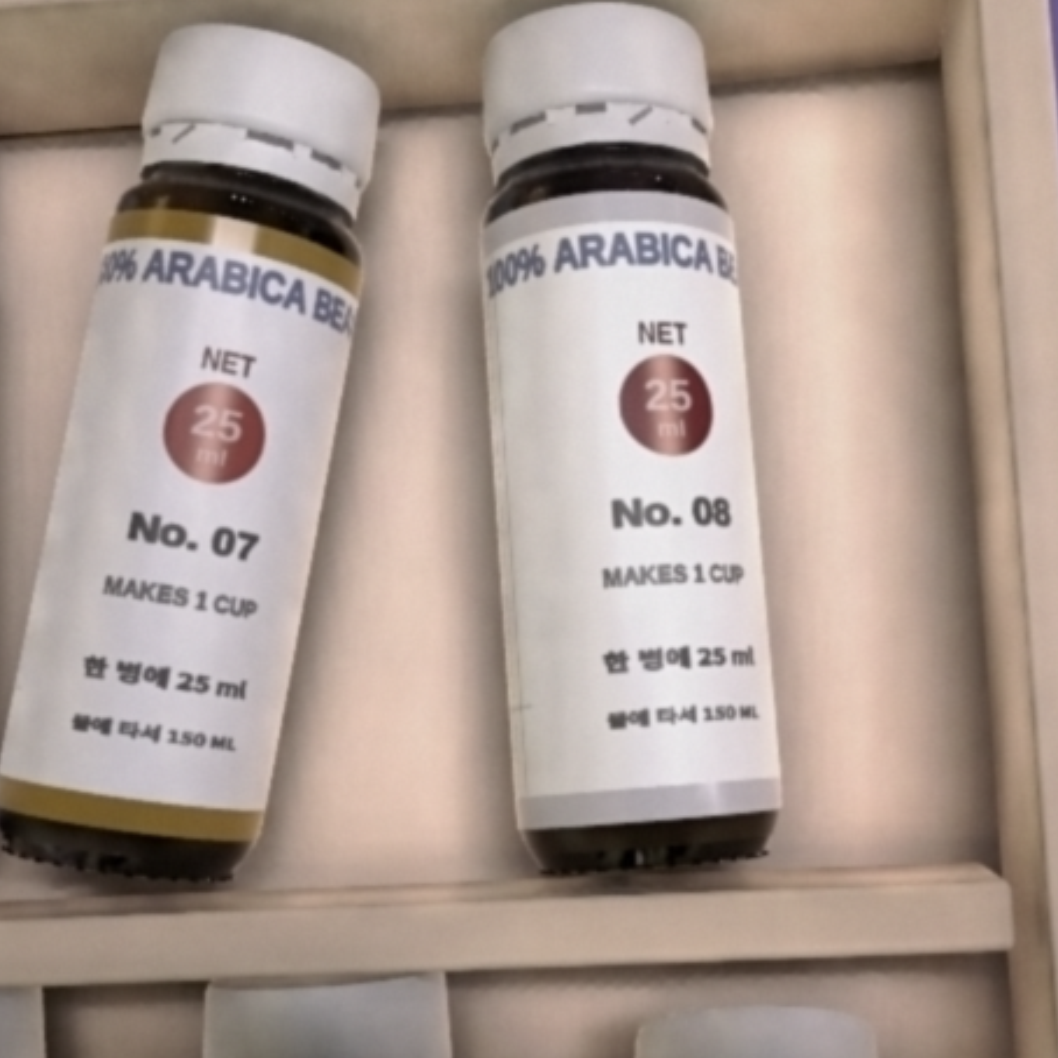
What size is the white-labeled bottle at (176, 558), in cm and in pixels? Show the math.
Real size ≈ 6.3 cm
Edges: (114, 873), (254, 174)
Apparent size = √((254 - 114)² + (873 - 174)²) = 713 px
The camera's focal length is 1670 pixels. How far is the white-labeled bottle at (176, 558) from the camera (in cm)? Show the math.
Depth = focal length · real size / apparent size = 1670 · 6.3 / 713 = 14.8 cm
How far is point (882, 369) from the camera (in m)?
0.167
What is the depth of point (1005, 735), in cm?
15.2
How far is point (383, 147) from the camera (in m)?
0.175
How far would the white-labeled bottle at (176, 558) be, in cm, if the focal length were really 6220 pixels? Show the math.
Depth = focal length · real size / apparent size = 6220 · 6.3 / 713 = 55.0 cm
